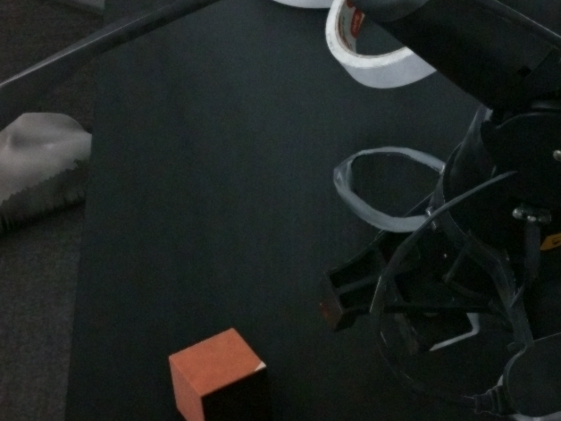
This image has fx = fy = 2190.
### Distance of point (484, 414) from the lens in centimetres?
101.5

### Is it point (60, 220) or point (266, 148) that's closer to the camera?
point (266, 148)

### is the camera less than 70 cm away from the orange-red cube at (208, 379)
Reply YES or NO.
NO

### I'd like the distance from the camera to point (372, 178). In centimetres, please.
115.4

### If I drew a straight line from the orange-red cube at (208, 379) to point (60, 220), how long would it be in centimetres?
131.9

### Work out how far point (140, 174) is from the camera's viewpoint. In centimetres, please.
117.3

